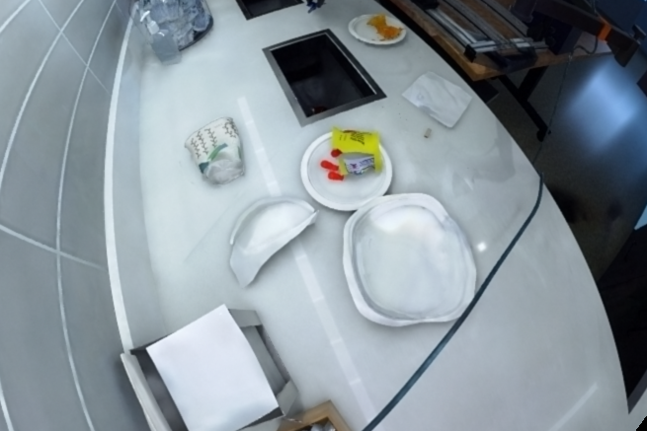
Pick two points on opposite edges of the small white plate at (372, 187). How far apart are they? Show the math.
Real span ≈ 14.9 cm
Opposite edges: (301, 163), (390, 183)
Span in pixels = √((390 - 301)² + (183 - 163)²) = 91 px
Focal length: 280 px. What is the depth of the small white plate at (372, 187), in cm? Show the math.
Distance = focal length · real span / span in pixels = 280 · 14.9 / 91 = 45.8 cm
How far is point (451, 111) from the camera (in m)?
0.505
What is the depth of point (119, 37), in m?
0.592
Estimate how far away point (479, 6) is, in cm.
78.5
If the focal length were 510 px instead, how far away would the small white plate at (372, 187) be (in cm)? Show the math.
Distance = focal length · real span / span in pixels = 510 · 14.9 / 91 = 83.5 cm
